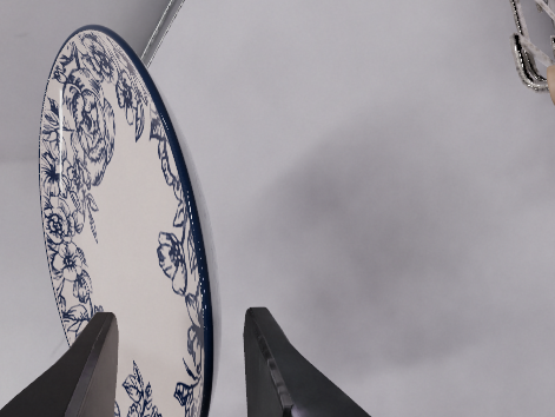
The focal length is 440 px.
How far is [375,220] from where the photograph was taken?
42.7cm

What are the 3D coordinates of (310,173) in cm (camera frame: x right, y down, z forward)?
(3.6, -3.8, 48.4)

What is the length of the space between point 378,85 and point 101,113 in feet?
0.916

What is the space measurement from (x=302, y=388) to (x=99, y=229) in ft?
0.567

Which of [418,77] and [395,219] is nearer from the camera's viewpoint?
[418,77]

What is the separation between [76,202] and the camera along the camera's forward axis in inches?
10.24

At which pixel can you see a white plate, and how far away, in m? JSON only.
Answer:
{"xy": [124, 225], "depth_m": 0.201}

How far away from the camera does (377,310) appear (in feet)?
1.417

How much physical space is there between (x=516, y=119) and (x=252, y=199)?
1.111 ft

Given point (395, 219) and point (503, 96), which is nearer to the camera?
point (503, 96)

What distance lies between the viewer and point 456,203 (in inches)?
14.20

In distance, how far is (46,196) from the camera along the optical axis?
0.272 metres

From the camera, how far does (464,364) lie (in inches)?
14.16

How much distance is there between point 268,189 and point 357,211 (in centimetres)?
13.6

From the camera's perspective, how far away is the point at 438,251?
1.237ft

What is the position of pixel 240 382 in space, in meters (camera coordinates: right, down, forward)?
(-0.048, 0.255, 0.619)

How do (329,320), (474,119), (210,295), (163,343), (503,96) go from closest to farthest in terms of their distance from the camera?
(210,295) < (163,343) < (503,96) < (474,119) < (329,320)

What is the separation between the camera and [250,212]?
568 mm
